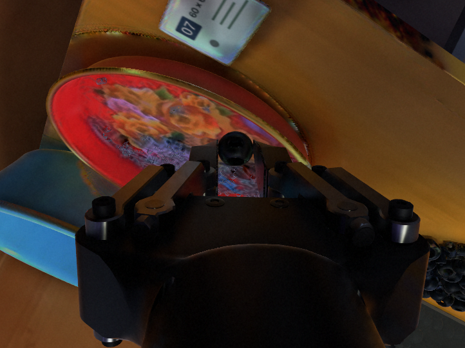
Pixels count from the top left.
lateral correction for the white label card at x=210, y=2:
Left.
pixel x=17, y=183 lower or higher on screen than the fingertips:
Lower.
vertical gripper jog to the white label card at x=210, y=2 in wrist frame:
3 in up.
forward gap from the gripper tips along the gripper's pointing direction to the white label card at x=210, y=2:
1 in.
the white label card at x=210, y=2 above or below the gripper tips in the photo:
Above.
